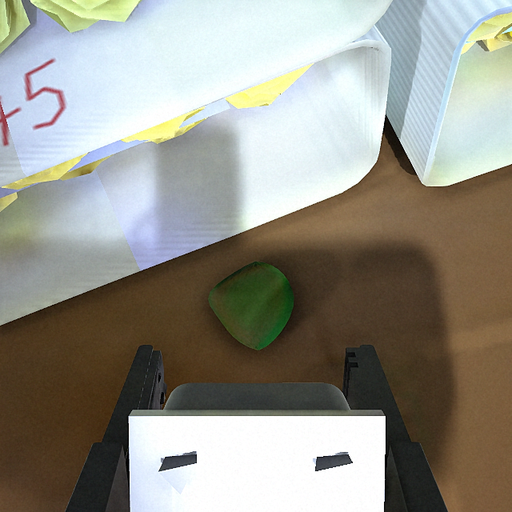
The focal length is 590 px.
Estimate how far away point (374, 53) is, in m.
0.157
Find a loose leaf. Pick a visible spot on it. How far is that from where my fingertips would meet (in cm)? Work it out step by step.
Where the fingertips would meet: pixel (256, 370), depth ≈ 15.6 cm
Loose leaf: pixel (253, 290), depth ≈ 20.0 cm
Ahead = object depth − fingertip depth = 20.0 − 15.6 = 4.4 cm
Right of the fingertips ≈ -0.1 cm
Down from the fingertips ≈ -1.9 cm
Total distance = √(ahead² + right² + down²) = √(4.4² + (-0.1)² + (-1.9)²) = 4.8 cm
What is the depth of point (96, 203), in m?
0.216
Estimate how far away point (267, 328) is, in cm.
19.7
